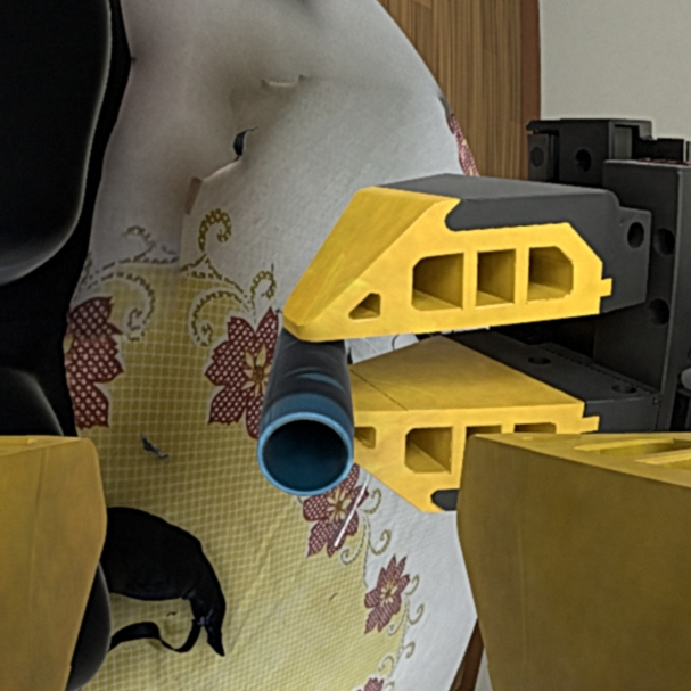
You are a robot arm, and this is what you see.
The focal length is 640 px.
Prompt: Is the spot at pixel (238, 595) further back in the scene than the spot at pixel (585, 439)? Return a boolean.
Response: true

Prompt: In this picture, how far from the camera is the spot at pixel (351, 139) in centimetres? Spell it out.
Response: thirty-five centimetres

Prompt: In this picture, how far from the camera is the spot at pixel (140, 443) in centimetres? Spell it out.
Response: twenty-seven centimetres

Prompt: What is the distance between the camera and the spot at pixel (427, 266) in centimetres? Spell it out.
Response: thirteen centimetres

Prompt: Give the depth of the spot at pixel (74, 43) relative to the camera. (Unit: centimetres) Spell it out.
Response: fourteen centimetres

